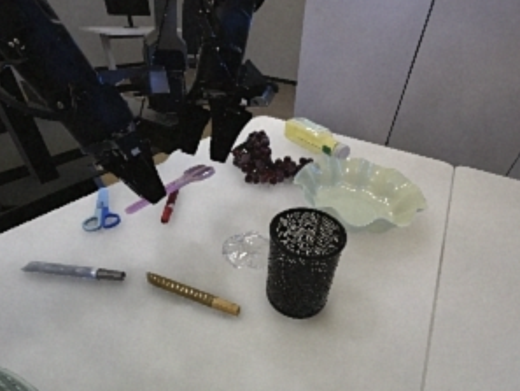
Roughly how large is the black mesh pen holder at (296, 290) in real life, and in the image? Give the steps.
Real size ≈ 12.9 cm
Opposite edges: (302, 318), (309, 209)
Size in the image = √((309 - 302)² + (318 - 209)²) = 109 px
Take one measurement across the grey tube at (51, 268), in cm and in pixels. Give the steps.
Real size ≈ 9.4 cm
Opposite edges: (24, 265), (96, 273)
Size in the image = √((96 - 24)² + (273 - 265)²) = 72 px
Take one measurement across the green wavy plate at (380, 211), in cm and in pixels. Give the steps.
Real size ≈ 20.6 cm
Opposite edges: (302, 192), (425, 199)
Size in the image = √((425 - 302)² + (199 - 192)²) = 123 px
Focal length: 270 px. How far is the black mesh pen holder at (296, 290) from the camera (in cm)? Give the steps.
Distance = focal length · real size / size in the image = 270 · 12.9 / 109 = 32.0 cm
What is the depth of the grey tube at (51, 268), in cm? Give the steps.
Distance = focal length · real size / size in the image = 270 · 9.4 / 72 = 35.2 cm
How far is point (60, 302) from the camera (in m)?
0.322
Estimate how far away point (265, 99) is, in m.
0.394
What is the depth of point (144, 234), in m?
0.426
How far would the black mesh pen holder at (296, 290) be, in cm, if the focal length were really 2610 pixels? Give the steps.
Distance = focal length · real size / size in the image = 2610 · 12.9 / 109 = 308.9 cm
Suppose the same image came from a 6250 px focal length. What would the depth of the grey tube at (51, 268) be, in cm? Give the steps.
Distance = focal length · real size / size in the image = 6250 · 9.4 / 72 = 816.0 cm
